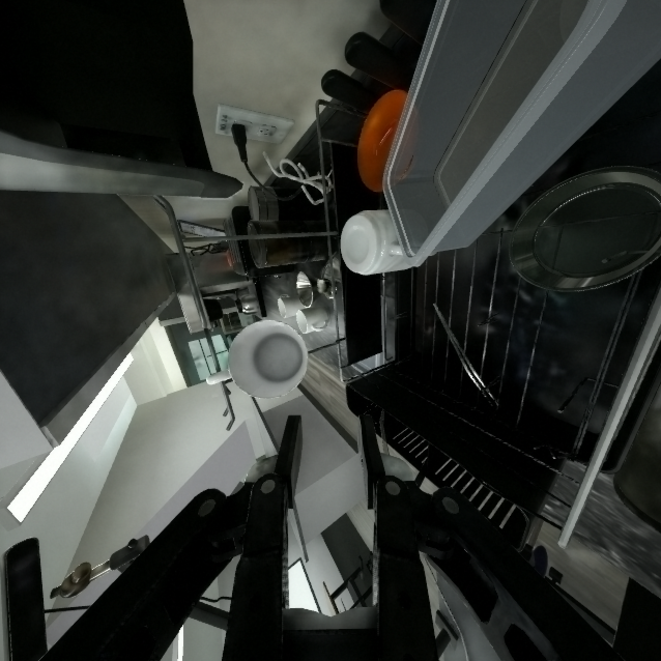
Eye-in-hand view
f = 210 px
- What's the depth of the dish seen at 614,195 in this frame? Use meters. Answer in a sentence.
- The estimated depth of the dish seen at 614,195 from the camera is 0.157 metres.
- What's the depth of the white mug seen at 313,314 in this frame? Use meters. Answer in a sentence.
- The estimated depth of the white mug seen at 313,314 from the camera is 0.665 metres.
- What's the depth of the white cup seen at 264,352 in this frame? Use meters. Answer in a sentence.
- The estimated depth of the white cup seen at 264,352 from the camera is 0.266 metres.
- What's the depth of point 5,514 in this frame? Use meters. Answer in a sentence.
- The estimated depth of point 5,514 from the camera is 1.039 metres.
- What's the depth of the translucent plastic container seen at 525,124 in this frame? Use meters. Answer in a sentence.
- The estimated depth of the translucent plastic container seen at 525,124 from the camera is 0.107 metres.
- What's the depth of point 122,139 in this frame? Use meters. Answer in a sentence.
- The estimated depth of point 122,139 from the camera is 0.079 metres.
- Estimate depth: point 47,104. Use meters. Tell me briefly.
- Point 47,104 is at a depth of 0.062 metres.
